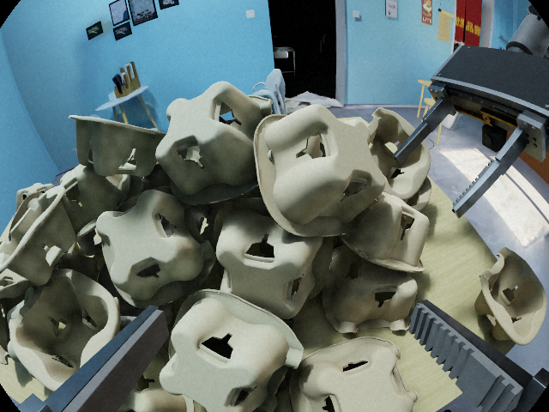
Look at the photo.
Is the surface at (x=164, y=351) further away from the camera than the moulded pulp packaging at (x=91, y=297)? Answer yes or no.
Yes.

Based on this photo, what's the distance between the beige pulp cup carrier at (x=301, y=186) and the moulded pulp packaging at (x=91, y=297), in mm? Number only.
195

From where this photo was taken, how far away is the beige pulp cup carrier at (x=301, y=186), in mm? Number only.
138

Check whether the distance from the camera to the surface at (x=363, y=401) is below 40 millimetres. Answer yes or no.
No.

